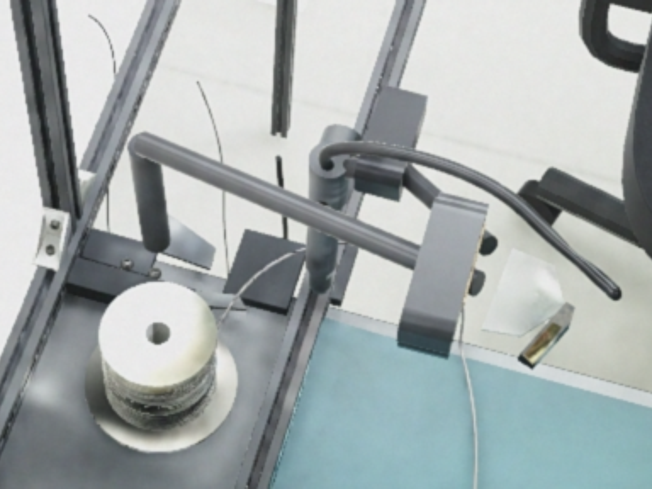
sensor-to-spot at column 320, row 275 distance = 111cm.
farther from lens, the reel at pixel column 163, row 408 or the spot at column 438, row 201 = The reel at pixel column 163, row 408.
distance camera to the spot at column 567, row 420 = 113cm.
